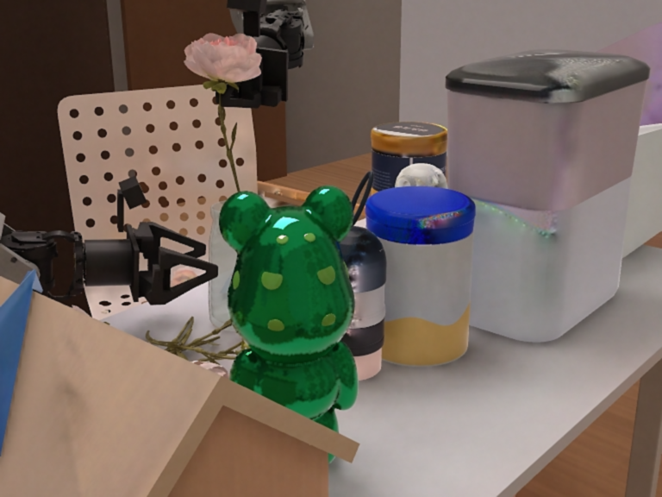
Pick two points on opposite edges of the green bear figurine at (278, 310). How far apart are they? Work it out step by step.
Real size ≈ 10.8 cm
Edge pixels: (227, 312), (354, 308)
Apparent size = √((354 − 227)² + (312 − 308)²) = 127 px
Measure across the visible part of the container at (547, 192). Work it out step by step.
Real size ≈ 29.6 cm
Edge pixels: (547, 103), (547, 341)
Apparent size = 341 − 103 = 238 px
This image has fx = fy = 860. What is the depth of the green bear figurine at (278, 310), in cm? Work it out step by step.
Distance = focal length × real size / apparent size = 860 × 10.8 / 127 = 73.1 cm
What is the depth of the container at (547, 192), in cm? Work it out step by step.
Distance = focal length × real size / apparent size = 860 × 29.6 / 238 = 107.0 cm
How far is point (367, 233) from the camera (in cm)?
94.5
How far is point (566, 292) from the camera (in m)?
1.06
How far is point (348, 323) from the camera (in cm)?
74.0
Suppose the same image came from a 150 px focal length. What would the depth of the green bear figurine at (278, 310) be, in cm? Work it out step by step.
Distance = focal length × real size / apparent size = 150 × 10.8 / 127 = 12.8 cm
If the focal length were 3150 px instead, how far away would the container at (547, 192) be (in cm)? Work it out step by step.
Distance = focal length × real size / apparent size = 3150 × 29.6 / 238 = 391.8 cm
